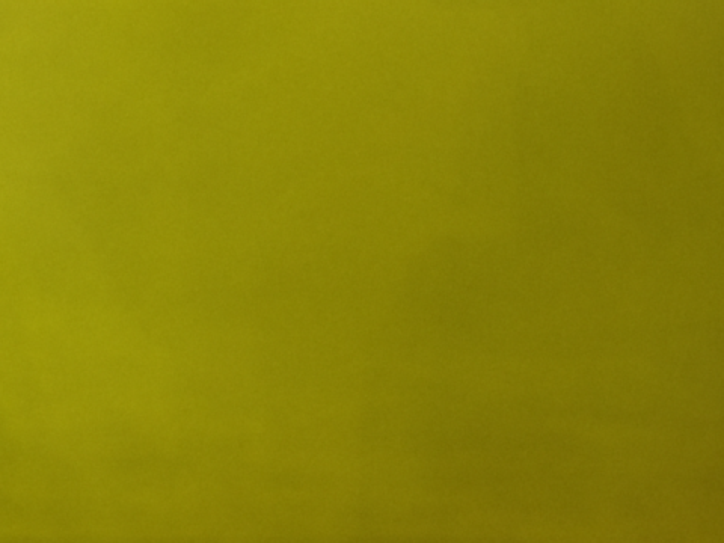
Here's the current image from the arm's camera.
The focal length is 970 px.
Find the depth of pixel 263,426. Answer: That's 81 mm.
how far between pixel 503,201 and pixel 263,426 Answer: Best guess: 28 mm.
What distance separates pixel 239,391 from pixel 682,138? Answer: Somewhere around 40 mm.
